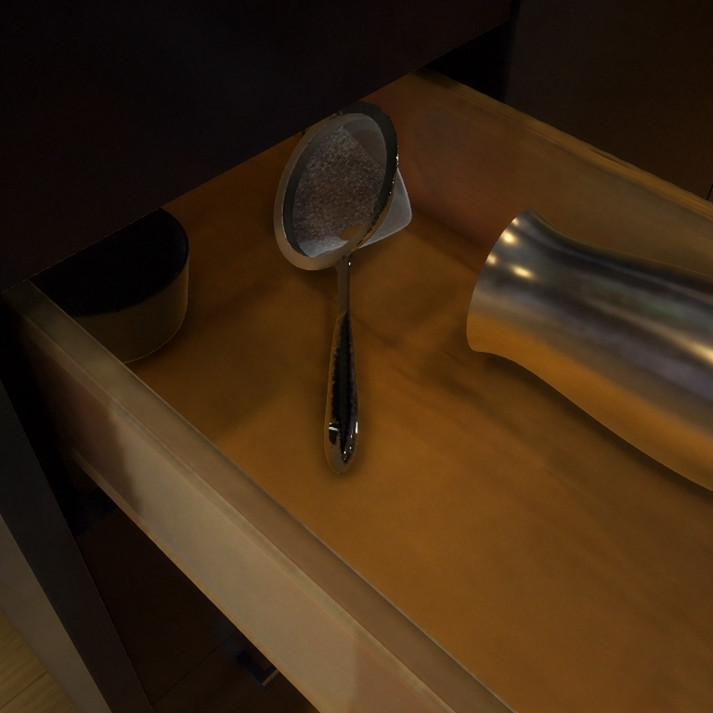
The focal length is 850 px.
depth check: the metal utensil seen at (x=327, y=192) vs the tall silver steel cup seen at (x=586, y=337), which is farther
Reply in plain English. I think the metal utensil.
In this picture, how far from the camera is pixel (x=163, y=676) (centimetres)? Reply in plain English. About 57.4 centimeters from the camera.
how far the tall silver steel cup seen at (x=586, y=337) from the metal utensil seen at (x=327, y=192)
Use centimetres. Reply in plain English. It comes to 21.3 centimeters.
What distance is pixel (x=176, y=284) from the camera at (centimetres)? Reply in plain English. Roughly 42.4 centimeters from the viewpoint.
